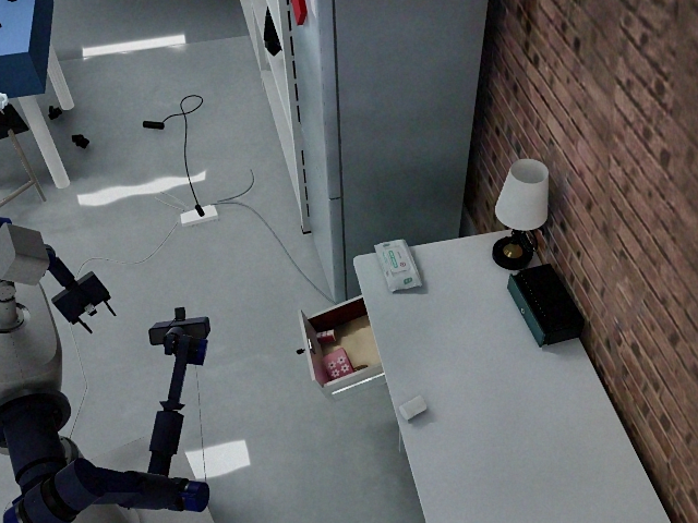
measured distance the table lamp at <521, 202> to the dark box at <532, 288> - 0.3 metres.
the table lamp at <521, 202> depth - 2.3 metres.
the dark box at <532, 288> camera distance - 2.3 metres.
the spot at pixel <253, 298> distance from lens - 3.4 metres.
the spot at pixel <532, 314> depth value - 2.3 metres.
the spot at pixel <175, 264> depth (from camera) - 3.5 metres.
